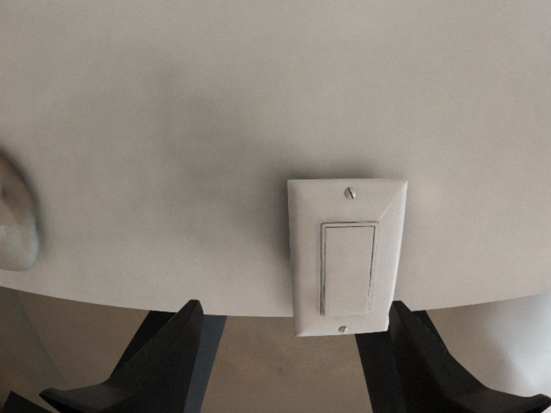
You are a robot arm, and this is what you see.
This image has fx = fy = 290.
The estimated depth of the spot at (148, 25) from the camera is 16.6cm.
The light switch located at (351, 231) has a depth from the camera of 16.5cm.
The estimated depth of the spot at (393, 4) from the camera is 15.1cm.
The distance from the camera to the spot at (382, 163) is 18.5cm.
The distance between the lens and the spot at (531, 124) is 16.2cm.
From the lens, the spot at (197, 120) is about 18.6cm away.
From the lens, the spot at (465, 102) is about 16.6cm away.
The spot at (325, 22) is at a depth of 16.0cm.
